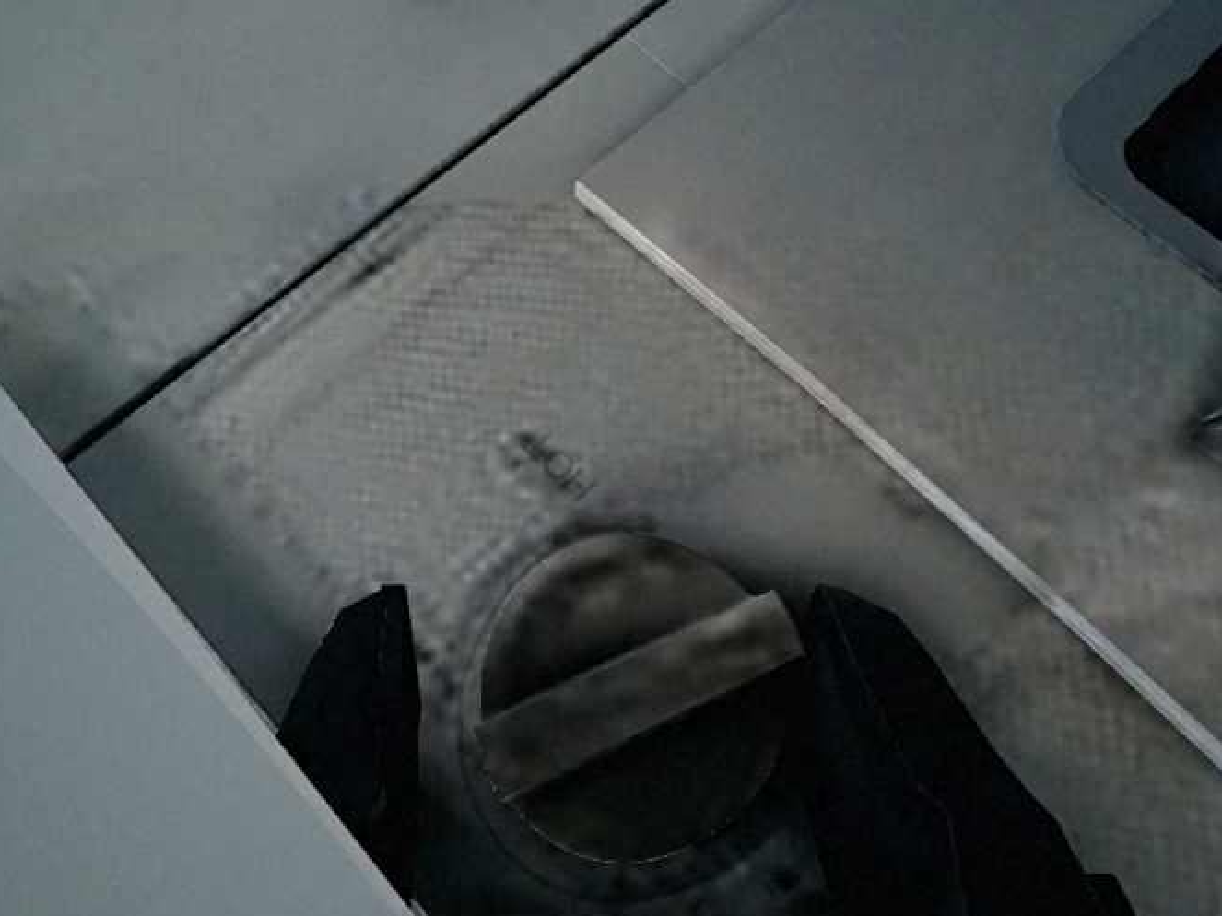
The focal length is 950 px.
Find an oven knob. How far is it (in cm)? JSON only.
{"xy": [616, 719], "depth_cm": 11.5}
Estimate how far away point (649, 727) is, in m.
0.115
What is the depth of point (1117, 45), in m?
0.171
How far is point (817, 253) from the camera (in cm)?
15.7
